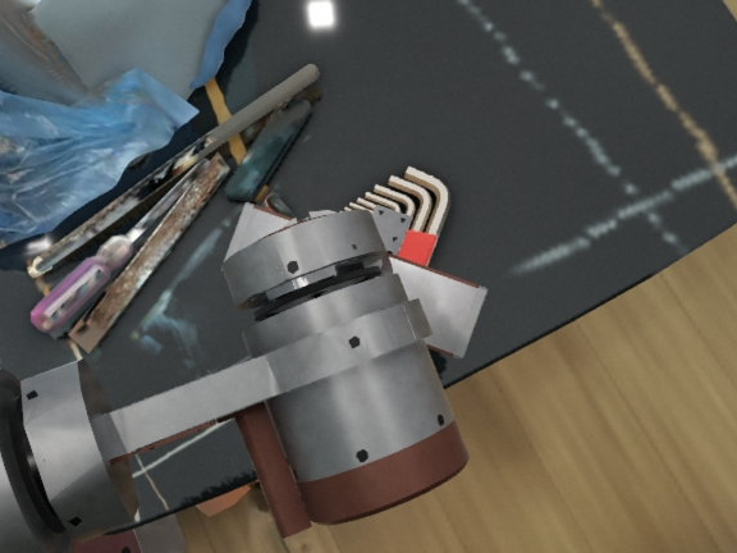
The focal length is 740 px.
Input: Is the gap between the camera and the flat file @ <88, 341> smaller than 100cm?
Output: Yes
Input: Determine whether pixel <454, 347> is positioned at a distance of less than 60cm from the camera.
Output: Yes
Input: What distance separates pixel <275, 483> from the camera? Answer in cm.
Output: Depth: 27.2cm.
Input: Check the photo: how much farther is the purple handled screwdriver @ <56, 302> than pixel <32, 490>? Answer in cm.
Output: 36.0cm more distance.
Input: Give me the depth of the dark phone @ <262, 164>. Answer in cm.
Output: 65.2cm.
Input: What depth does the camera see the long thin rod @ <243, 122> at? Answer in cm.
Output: Close to 65.1cm.
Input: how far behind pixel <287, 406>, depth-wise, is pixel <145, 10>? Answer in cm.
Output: 30.9cm.
